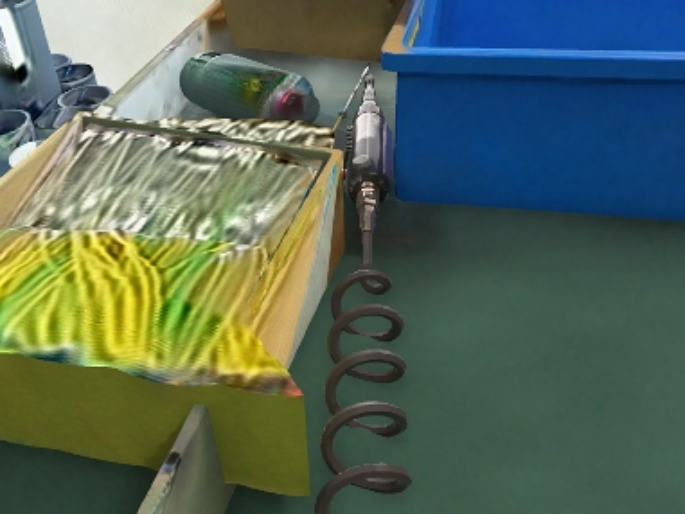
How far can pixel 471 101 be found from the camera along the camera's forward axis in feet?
1.87

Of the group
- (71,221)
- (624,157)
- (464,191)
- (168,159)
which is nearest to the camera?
(71,221)

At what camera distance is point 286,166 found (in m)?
0.53

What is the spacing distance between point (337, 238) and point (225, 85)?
249 mm

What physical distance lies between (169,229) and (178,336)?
0.489 ft

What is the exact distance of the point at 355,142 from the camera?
0.67 m

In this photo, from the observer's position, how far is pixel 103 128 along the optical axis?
0.58m

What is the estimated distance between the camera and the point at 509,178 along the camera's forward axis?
1.995 ft

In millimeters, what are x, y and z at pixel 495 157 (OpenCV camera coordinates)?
(125, -83, 597)

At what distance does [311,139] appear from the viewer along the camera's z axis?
552mm

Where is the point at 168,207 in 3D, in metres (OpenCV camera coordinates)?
(-0.131, -0.037, 0.505)

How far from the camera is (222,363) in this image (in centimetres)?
34.9

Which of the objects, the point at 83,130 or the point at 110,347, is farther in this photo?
the point at 83,130

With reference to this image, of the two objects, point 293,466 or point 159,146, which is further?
point 159,146

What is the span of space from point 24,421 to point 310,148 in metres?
0.29

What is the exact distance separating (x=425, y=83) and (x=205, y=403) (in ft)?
1.11

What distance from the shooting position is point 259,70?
69.0 cm

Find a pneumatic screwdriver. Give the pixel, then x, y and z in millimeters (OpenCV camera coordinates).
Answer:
(367, 193), at (21, -55, 605)
